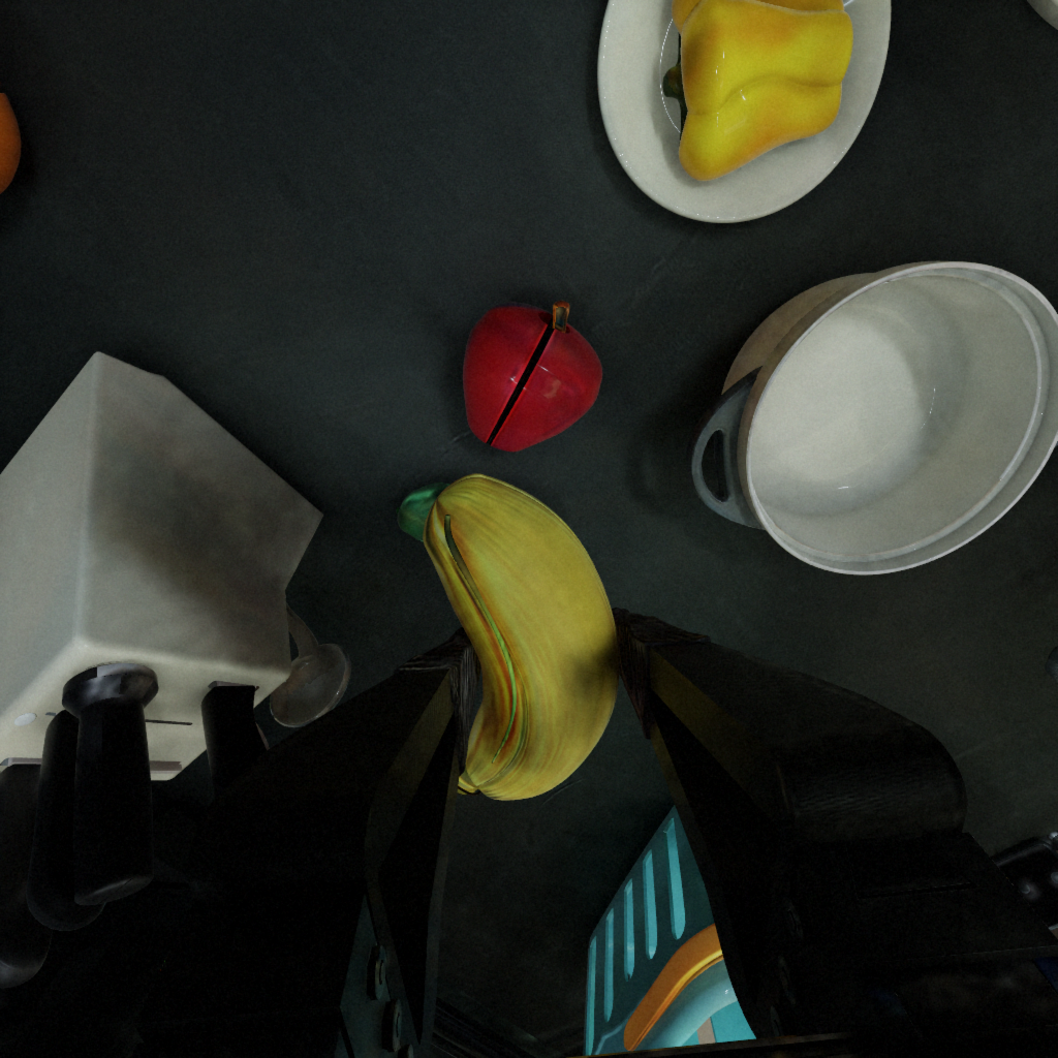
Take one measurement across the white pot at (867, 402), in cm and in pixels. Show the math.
Physical size ≈ 12.1 cm
Edges: (756, 329), (1027, 488)
Apparent size = √((1027 - 756)² + (488 - 329)²) = 314 px
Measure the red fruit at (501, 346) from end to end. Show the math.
Physical size ≈ 4.7 cm
Edges: (466, 414), (524, 303)
Apparent size = √((524 - 466)² + (414 - 303)²) = 125 px
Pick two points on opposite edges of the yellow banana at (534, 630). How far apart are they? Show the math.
Physical size ≈ 3.1 cm
Edges: (470, 640), (613, 620)
Apparent size = √((613 - 470)² + (640 - 620)²) = 144 px
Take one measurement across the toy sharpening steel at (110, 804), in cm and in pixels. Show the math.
Physical size ≈ 5.7 cm
Edges: (110, 663), (110, 901)
Apparent size = 901 - 663 = 238 px
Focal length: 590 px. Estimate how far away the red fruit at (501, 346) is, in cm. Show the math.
Depth = focal length × physical size / apparent size = 590 × 4.7 / 125 = 22.2 cm
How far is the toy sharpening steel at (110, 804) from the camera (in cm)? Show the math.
Depth = focal length × physical size / apparent size = 590 × 5.7 / 238 = 14.1 cm
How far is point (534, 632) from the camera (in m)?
0.12
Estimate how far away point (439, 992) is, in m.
0.46
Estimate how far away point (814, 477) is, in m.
0.28
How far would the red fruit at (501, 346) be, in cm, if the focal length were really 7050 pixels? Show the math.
Depth = focal length × physical size / apparent size = 7050 × 4.7 / 125 = 265.1 cm
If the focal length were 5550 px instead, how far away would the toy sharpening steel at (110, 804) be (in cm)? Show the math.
Depth = focal length × physical size / apparent size = 5550 × 5.7 / 238 = 132.9 cm
